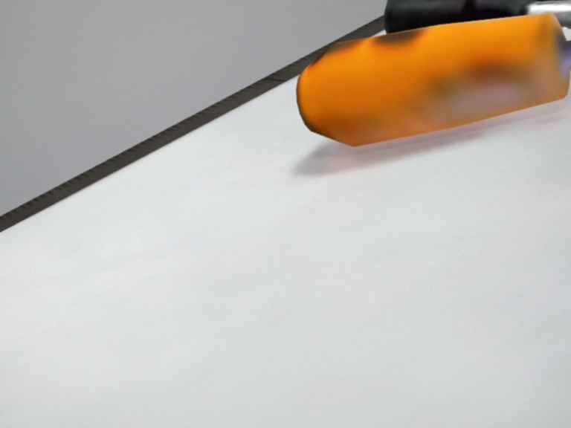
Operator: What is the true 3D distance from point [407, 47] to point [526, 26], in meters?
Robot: around 0.034 m
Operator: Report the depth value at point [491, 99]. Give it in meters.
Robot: around 0.316 m
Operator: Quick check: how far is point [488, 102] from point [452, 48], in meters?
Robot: around 0.018 m
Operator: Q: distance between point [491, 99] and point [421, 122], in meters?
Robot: around 0.022 m
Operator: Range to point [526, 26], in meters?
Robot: around 0.310 m
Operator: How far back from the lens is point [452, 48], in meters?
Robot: around 0.317 m
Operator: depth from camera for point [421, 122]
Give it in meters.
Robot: around 0.328 m
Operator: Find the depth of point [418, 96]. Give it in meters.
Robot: around 0.321 m
